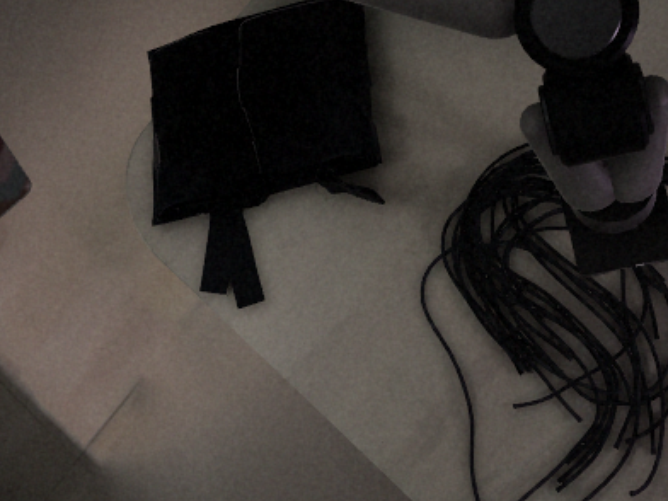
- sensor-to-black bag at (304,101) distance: 82.0 cm
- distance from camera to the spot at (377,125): 84.0 cm
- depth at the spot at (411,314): 81.1 cm
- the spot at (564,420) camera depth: 76.5 cm
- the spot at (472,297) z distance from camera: 79.5 cm
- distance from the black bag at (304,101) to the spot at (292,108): 1.1 cm
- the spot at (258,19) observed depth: 84.5 cm
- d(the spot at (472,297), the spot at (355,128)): 16.4 cm
